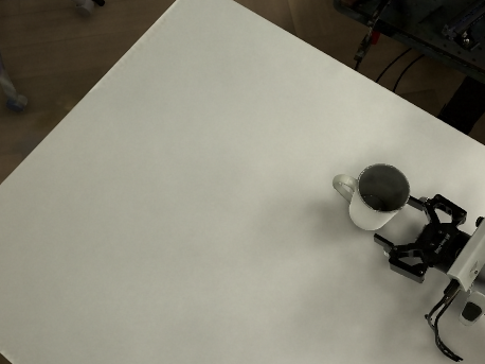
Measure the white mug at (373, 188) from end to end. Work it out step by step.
Real size ~ 8.9 cm
Edges: (363, 170), (390, 219)
Size in pixels = sqrt((390 - 363)**2 + (219 - 170)**2) = 56 px
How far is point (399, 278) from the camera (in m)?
0.98
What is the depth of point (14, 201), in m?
1.05
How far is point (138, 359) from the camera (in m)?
0.93
